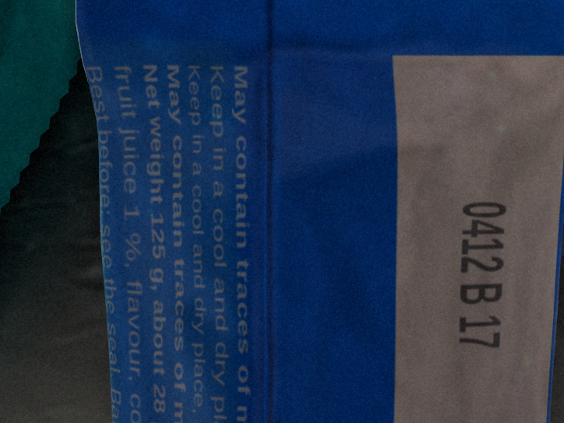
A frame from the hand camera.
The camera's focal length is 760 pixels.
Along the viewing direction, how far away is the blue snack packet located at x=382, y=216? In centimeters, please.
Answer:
7.9 centimeters
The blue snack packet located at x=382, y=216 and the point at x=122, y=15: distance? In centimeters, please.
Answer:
3.6 centimeters
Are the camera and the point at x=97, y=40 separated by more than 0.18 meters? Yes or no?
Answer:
no
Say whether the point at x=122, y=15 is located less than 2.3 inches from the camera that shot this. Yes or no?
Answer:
no
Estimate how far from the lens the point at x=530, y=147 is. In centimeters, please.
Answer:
8.2 centimeters
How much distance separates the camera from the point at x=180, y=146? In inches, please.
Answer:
3.4 inches
